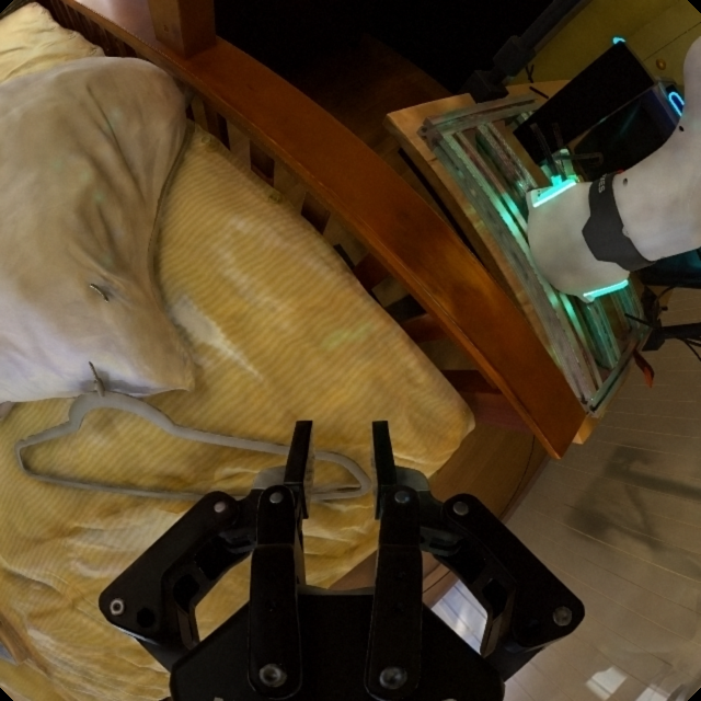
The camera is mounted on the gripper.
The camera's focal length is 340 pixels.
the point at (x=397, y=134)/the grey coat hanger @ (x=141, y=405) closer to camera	the grey coat hanger @ (x=141, y=405)
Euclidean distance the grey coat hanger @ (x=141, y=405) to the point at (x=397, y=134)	18.2 inches
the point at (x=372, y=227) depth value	9.9 inches
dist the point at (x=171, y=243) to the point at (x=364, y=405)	10.7 inches
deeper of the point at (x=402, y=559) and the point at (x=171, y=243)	the point at (x=171, y=243)
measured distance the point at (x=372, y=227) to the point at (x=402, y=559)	9.2 inches
